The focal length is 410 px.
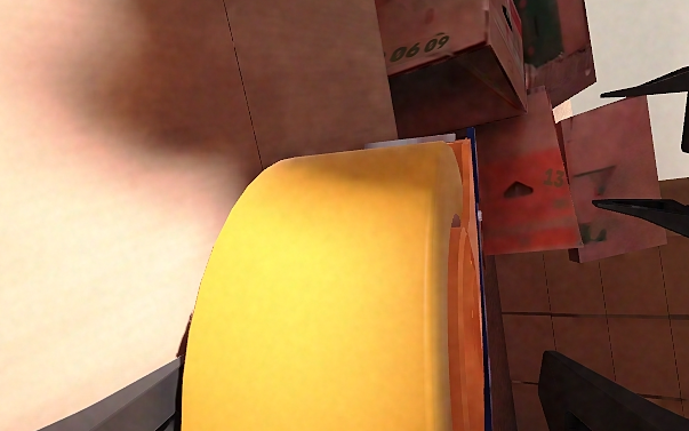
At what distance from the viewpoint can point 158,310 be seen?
12.3 cm

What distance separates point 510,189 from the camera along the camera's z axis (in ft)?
3.540

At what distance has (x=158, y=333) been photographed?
12.3cm

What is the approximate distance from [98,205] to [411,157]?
82 mm

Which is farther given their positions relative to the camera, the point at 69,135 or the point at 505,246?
the point at 505,246

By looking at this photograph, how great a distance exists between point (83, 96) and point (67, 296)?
0.163 feet

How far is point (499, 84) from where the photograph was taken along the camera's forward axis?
3.385 feet

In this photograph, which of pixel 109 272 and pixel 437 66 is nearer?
pixel 109 272

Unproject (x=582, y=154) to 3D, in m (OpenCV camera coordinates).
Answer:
(0.598, -0.153, 0.995)

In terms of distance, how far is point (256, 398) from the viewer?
85mm

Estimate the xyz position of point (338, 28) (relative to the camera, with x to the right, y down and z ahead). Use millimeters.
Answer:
(-2, -100, 216)

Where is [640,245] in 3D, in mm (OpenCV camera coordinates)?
(733, 73, 982)

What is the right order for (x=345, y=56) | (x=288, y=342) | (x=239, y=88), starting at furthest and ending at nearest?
(x=345, y=56) > (x=239, y=88) > (x=288, y=342)

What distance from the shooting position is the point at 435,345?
8.0cm

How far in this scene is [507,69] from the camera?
0.850m

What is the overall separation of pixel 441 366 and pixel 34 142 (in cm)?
10.4

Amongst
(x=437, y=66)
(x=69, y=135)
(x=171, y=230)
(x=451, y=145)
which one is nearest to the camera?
(x=69, y=135)

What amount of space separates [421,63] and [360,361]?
0.857 metres

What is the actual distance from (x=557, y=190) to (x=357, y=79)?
0.952 meters

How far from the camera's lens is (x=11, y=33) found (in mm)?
96

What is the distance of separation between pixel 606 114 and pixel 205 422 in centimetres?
115.7

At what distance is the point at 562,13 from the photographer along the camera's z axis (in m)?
1.193

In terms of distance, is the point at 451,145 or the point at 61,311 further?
the point at 451,145
